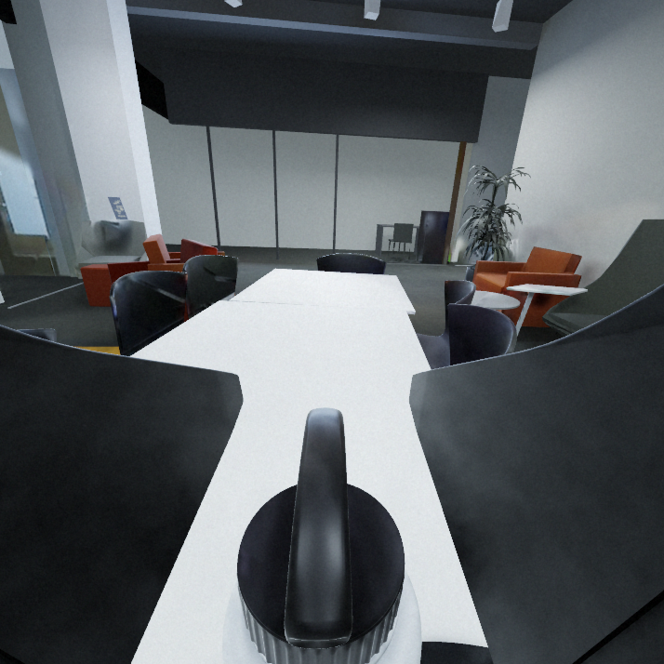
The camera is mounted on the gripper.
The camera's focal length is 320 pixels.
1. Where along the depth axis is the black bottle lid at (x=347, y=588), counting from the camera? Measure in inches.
3.3
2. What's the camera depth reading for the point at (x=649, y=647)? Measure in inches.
1.1
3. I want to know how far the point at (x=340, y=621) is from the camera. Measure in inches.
3.1
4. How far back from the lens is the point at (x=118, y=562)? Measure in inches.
2.0
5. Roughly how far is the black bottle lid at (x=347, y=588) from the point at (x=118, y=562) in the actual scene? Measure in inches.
2.3
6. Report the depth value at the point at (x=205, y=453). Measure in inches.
3.2
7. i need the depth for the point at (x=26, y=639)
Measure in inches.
1.5
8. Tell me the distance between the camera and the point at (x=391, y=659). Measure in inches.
4.8
